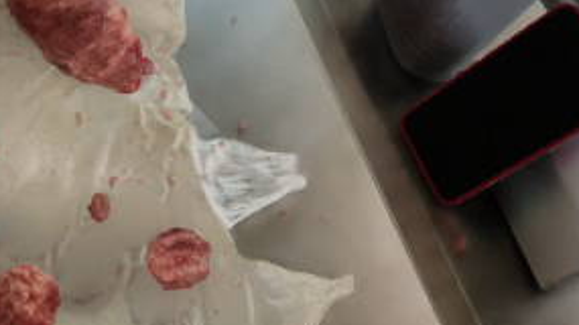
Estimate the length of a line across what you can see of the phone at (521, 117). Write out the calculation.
Real size ≈ 8.0 cm
Opposite edges: (485, 56), (543, 154)
Apparent size = √((543 − 485)² + (154 − 56)²) = 114 px
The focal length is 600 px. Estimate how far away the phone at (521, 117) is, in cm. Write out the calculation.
Distance from the camera = focal length × real size / apparent size = 600 × 8.0 / 114 = 42.1 cm
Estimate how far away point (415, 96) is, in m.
0.504
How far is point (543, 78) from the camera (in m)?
0.408
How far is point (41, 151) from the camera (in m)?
0.748
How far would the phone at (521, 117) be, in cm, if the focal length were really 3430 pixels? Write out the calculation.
Distance from the camera = focal length × real size / apparent size = 3430 × 8.0 / 114 = 240.7 cm
